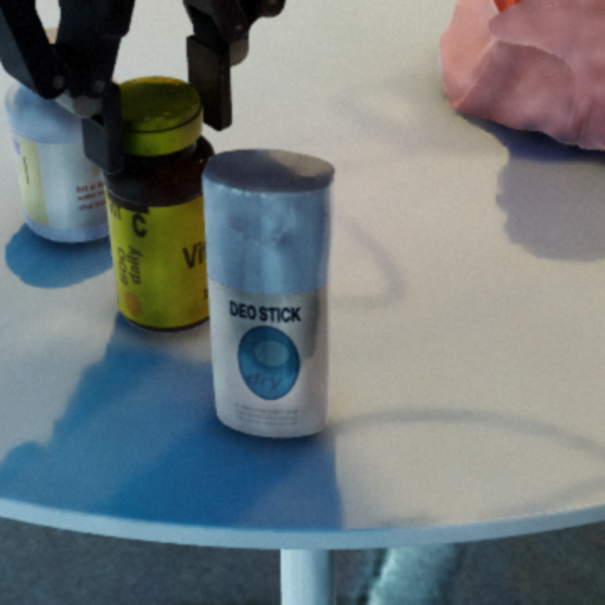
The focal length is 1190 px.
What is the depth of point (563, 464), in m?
0.47
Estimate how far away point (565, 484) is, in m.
0.46
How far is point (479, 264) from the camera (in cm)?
57.6
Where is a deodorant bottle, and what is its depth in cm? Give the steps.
Pixel: (256, 353)
Opposite edges: (211, 355), (331, 355)
Span in pixels = 331 - 211 = 120 px
True span ≈ 4.7 cm
Distance from the camera = focal length · true span / span in pixels = 1190 · 4.7 / 120 = 46.6 cm
